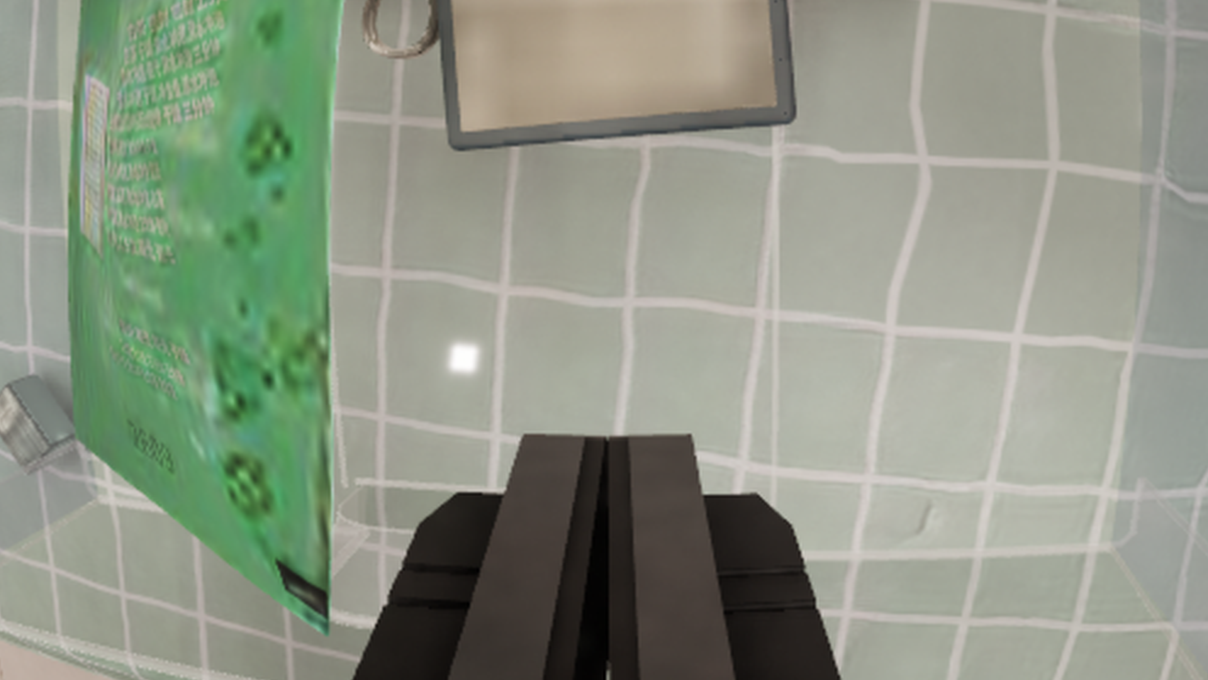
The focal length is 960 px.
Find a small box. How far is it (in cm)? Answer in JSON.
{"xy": [641, 28], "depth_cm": 13.4}
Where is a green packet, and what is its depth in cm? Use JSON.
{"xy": [203, 20], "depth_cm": 12.2}
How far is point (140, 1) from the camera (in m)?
0.137
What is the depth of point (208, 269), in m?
0.120
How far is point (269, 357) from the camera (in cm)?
11.6
